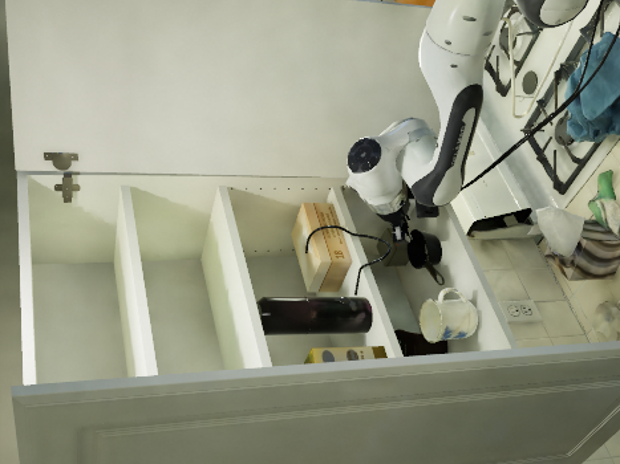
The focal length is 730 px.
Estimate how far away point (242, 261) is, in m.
1.423
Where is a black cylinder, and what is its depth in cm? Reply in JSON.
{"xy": [312, 312], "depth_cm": 141.6}
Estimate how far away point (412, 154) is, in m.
1.331
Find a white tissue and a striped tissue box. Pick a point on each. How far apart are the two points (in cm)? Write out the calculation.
White tissue: at (566, 232), depth ≈ 171.0 cm
Striped tissue box: at (604, 251), depth ≈ 172.5 cm
Offset in the image plane ≈ 10.6 cm
Depth offset = 172.5 - 171.0 = 1.5 cm
Total distance = √(offset in the image plane² + depth offset²) = √(10.6² + 1.5²) = 10.7 cm
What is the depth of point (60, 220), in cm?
151.6
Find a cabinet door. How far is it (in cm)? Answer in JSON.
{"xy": [106, 458], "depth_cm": 84.1}
